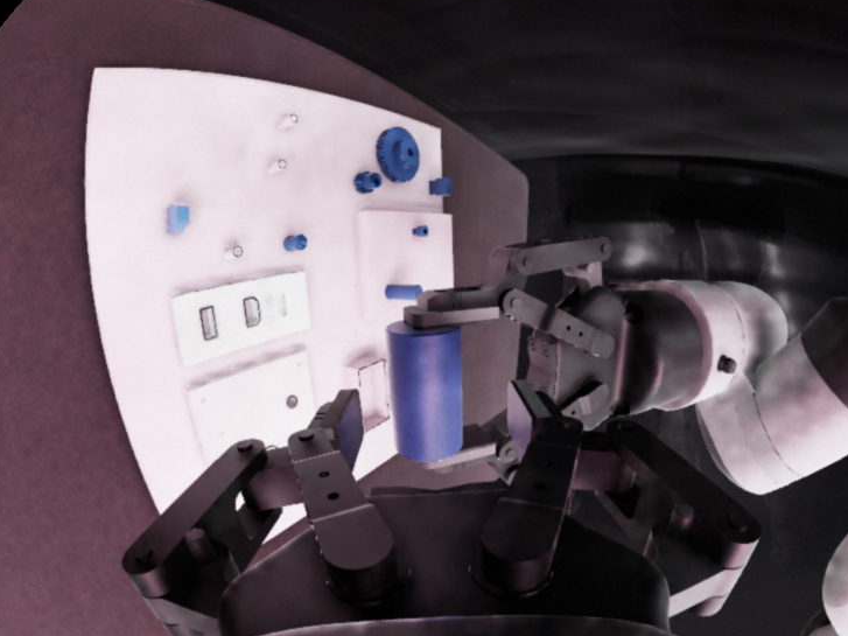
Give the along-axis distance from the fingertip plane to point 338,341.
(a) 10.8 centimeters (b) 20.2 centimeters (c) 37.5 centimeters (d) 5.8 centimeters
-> (b) 20.2 centimeters
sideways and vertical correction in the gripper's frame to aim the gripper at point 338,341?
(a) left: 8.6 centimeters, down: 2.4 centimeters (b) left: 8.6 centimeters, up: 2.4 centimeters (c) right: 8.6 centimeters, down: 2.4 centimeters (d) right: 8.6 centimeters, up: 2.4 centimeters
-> (a) left: 8.6 centimeters, down: 2.4 centimeters
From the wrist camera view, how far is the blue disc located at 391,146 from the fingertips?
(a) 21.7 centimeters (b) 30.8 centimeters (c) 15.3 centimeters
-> (b) 30.8 centimeters
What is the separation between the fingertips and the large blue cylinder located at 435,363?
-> 1.8 centimeters
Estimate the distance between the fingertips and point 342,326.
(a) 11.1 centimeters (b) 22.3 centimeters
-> (b) 22.3 centimeters
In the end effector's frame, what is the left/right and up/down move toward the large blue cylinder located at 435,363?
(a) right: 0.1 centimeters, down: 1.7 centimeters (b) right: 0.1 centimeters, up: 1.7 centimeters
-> (b) right: 0.1 centimeters, up: 1.7 centimeters
